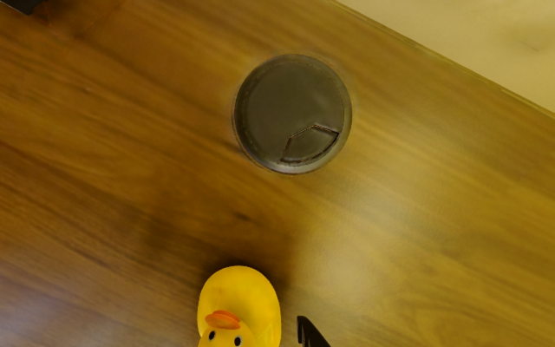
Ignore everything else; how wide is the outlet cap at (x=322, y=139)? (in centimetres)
1.7 centimetres or so.
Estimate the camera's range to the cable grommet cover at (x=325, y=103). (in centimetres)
Its depth is about 11.9 centimetres.
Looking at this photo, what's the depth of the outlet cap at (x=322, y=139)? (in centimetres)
About 12.2 centimetres from the camera.
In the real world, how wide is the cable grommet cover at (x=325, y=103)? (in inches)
About 2.8 inches, judging by the image.
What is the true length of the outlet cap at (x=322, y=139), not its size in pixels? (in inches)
Approximately 1.3 inches.
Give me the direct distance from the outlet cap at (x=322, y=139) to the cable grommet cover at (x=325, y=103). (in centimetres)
That's roughly 2.1 centimetres.
